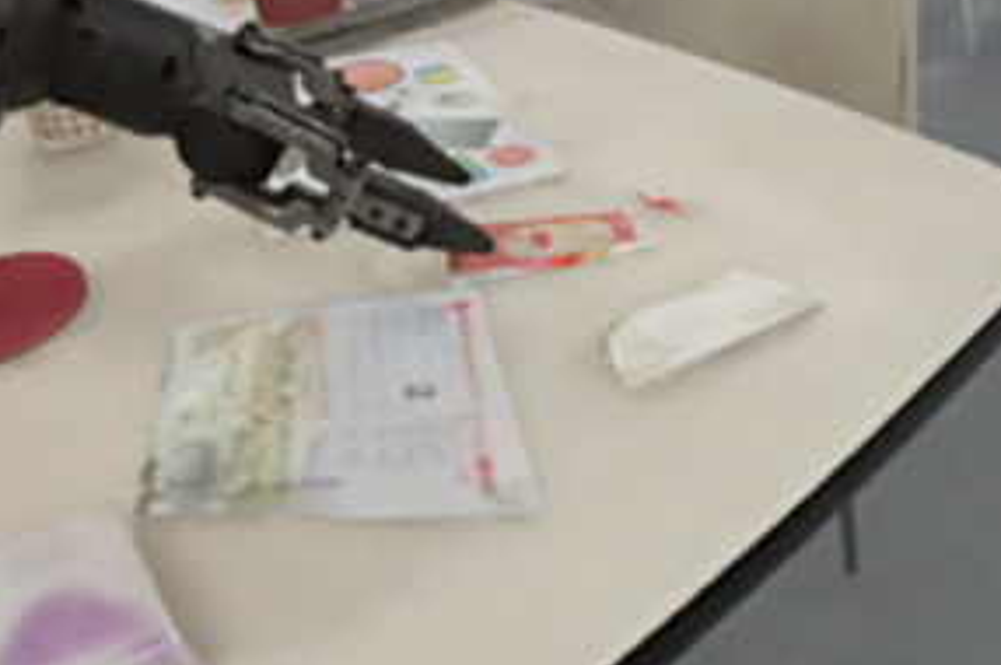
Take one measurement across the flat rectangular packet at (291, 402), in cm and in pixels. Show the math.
Real size ≈ 12.8 cm
Endpoints: (154, 402), (510, 402)
Apparent size = 510 - 154 = 356 px
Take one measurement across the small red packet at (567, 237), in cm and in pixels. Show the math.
Real size ≈ 8.5 cm
Endpoints: (448, 261), (640, 223)
Apparent size = √((640 - 448)² + (261 - 223)²) = 196 px
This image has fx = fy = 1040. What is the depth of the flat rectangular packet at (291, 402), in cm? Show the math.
Depth = focal length × real size / apparent size = 1040 × 12.8 / 356 = 37.4 cm
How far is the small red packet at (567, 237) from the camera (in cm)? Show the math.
Depth = focal length × real size / apparent size = 1040 × 8.5 / 196 = 45.1 cm
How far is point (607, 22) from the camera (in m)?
0.96
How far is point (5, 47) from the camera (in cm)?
33.2
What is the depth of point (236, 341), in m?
0.39
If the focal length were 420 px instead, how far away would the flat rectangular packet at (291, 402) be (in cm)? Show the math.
Depth = focal length × real size / apparent size = 420 × 12.8 / 356 = 15.1 cm
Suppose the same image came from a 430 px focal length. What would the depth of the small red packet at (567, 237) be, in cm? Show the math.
Depth = focal length × real size / apparent size = 430 × 8.5 / 196 = 18.6 cm
